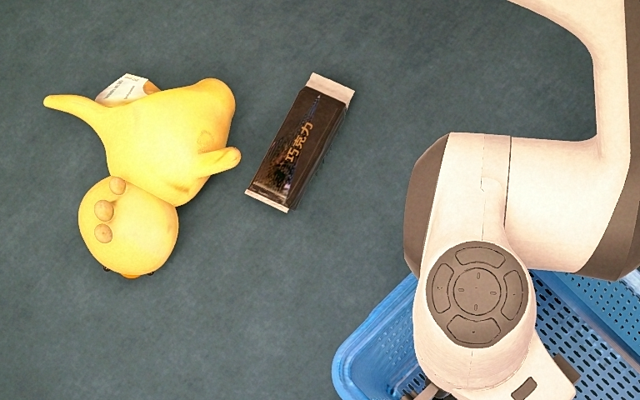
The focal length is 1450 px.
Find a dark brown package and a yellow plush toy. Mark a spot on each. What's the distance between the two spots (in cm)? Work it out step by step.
Dark brown package: at (310, 119), depth: about 139.0 cm
Yellow plush toy: at (139, 223), depth: about 131.9 cm
Gap across the image: about 18.4 cm
Depth gap = 139.0 - 131.9 = 7.1 cm
Distance = sqrt(gap across the image^2 + depth gap^2) = sqrt(18.4^2 + 7.1^2) = 19.7 cm
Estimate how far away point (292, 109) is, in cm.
139.6
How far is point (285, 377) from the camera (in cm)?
135.2
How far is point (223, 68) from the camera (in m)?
1.45
